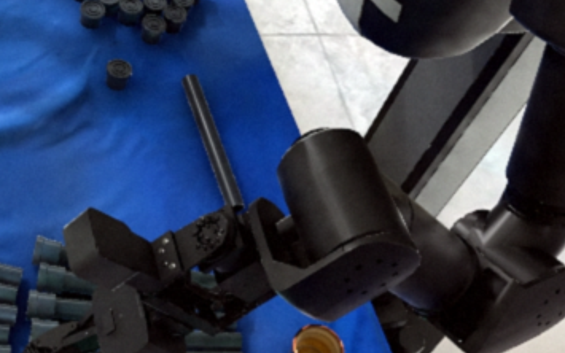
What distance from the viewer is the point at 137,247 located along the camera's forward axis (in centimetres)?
68.2

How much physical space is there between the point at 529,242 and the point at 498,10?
23.6 centimetres

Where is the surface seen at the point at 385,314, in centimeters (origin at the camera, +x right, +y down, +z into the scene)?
(19.0, 25.3, 166.9)

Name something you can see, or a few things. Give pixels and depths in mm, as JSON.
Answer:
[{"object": "black tube", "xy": [212, 143], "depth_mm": 1250}]

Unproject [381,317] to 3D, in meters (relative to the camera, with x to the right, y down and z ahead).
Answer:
(0.180, 0.258, 1.662)

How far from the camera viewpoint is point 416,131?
1325 mm

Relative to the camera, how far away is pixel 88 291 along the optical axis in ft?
3.51

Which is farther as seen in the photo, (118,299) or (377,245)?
(118,299)

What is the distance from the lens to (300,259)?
716mm

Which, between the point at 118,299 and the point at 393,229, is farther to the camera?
the point at 118,299

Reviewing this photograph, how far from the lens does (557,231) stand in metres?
0.85

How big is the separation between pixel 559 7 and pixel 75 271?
1.390 ft

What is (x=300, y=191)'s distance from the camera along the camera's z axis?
68.2cm

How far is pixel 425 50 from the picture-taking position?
0.98 metres

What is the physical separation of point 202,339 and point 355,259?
47.4 centimetres

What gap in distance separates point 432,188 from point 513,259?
526 mm

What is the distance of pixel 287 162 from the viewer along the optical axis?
2.303ft
